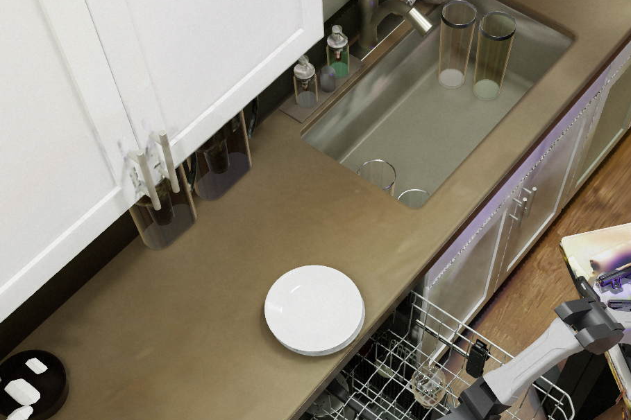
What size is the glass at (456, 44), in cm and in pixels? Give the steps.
Physical span ≈ 25.5 cm
Opposite edges: (455, 88), (459, 0)
Apparent span = √((459 − 455)² + (88 − 0)²) = 88 px
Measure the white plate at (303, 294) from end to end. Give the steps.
Physical span ≈ 20.3 cm
Opposite edges: (264, 308), (362, 308)
Apparent span = 362 − 264 = 98 px
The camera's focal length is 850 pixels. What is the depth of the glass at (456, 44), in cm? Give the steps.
Distance from the camera = focal length × physical span / apparent span = 850 × 25.5 / 88 = 246.3 cm
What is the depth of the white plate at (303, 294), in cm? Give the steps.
Distance from the camera = focal length × physical span / apparent span = 850 × 20.3 / 98 = 176.1 cm
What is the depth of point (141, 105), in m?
1.286
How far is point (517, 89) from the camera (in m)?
2.434
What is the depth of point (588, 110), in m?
2.397
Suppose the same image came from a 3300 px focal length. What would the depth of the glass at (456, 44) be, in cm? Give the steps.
Distance from the camera = focal length × physical span / apparent span = 3300 × 25.5 / 88 = 956.2 cm
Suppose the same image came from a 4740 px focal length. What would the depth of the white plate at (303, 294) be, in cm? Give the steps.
Distance from the camera = focal length × physical span / apparent span = 4740 × 20.3 / 98 = 981.9 cm
